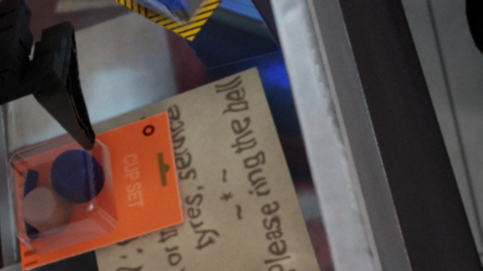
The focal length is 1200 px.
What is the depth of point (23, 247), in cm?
82.5
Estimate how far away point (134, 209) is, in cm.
80.3
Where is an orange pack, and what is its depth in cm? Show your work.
Pixel: (123, 198)
Edges: (12, 213), (175, 164)
Size in pixels = sqrt((175 - 12)^2 + (213 - 164)^2) = 170 px
True size ≈ 11.3 cm
Depth = focal length * true size / size in pixels = 1200 * 11.3 / 170 = 79.8 cm
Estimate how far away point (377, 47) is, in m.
1.290
